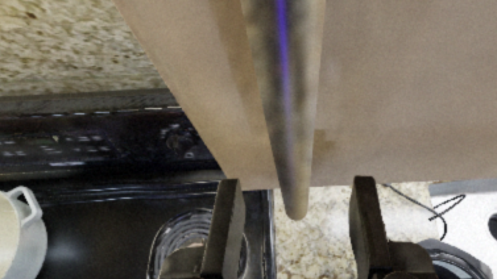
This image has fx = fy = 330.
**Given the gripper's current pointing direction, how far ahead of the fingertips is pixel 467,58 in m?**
Around 0.017 meters forward.

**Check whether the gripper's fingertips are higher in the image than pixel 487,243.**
Yep.

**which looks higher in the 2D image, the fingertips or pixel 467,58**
In the 2D image, pixel 467,58 appears higher than the fingertips.

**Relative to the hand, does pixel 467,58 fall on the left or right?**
The answer is right.

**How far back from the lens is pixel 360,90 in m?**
Looks like 0.123 meters.

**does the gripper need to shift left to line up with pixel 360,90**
Nope.

